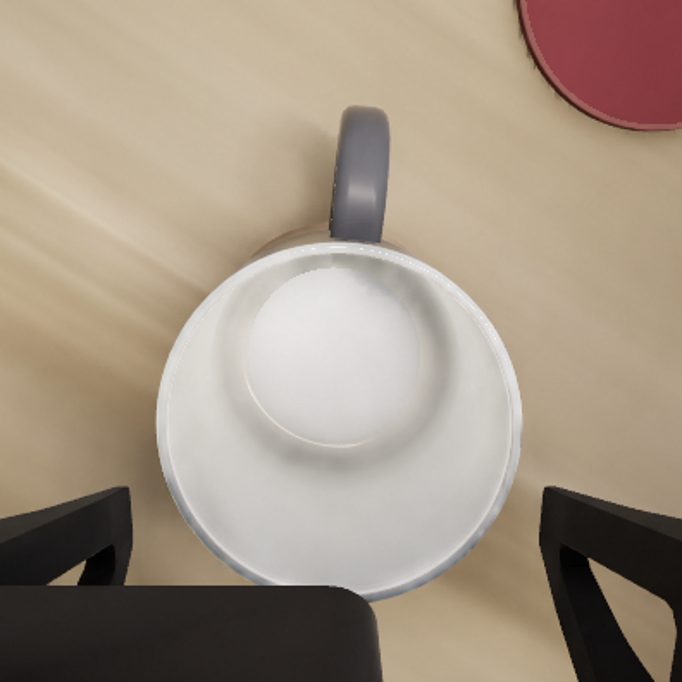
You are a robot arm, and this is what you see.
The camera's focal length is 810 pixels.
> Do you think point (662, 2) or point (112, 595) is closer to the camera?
Point (112, 595) is closer.
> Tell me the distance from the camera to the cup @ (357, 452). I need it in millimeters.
I'd estimate 262 mm.
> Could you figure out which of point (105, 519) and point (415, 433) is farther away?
My answer is point (415, 433).
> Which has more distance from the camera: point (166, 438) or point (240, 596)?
Point (166, 438) sits farther back.
